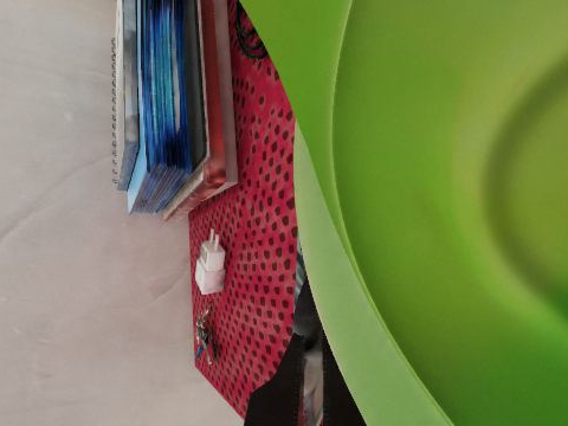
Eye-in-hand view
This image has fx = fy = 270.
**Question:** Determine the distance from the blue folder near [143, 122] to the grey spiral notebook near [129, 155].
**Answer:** 50 mm

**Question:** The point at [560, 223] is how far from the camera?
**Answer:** 68 mm

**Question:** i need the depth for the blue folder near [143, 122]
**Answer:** 244 mm

